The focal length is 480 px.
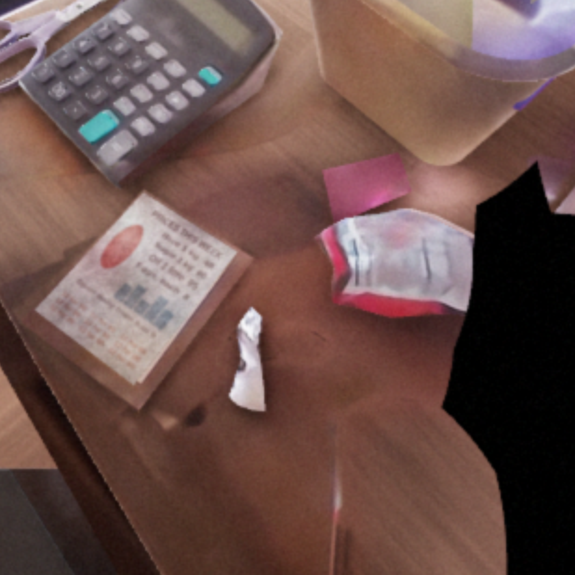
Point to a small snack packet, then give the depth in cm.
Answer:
(410, 255), 24.5 cm

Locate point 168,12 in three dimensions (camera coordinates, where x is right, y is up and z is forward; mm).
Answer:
(-86, 199, 328)

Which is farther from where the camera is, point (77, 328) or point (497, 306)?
point (77, 328)

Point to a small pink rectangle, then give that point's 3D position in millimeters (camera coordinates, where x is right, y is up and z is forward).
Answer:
(350,194), at (40, 60, 300)

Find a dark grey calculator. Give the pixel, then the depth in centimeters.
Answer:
[198, 71], 31.0 centimeters

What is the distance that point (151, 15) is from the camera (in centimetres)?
32.6

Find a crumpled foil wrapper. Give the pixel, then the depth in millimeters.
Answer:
[254,389], 256 millimeters

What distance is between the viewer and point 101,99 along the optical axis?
307mm

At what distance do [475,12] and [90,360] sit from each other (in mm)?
278

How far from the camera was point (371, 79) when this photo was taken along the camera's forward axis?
27.7 cm

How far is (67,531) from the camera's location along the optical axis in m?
0.727

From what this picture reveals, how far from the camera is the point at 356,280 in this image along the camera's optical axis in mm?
254

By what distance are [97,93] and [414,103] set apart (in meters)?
0.204

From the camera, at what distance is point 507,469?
0.016 metres

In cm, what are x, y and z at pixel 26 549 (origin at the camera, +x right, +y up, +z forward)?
(-34.1, -33.8, 66.8)

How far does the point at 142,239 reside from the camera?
11.39 inches

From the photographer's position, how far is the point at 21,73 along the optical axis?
1.067ft

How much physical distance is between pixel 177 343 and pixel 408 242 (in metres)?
0.135

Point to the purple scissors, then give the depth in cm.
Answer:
(45, 28), 33.8 cm

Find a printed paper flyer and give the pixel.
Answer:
[129, 280]

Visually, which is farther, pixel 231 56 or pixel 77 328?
pixel 231 56

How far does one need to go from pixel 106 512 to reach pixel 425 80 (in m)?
0.280

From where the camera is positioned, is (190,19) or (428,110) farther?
(190,19)
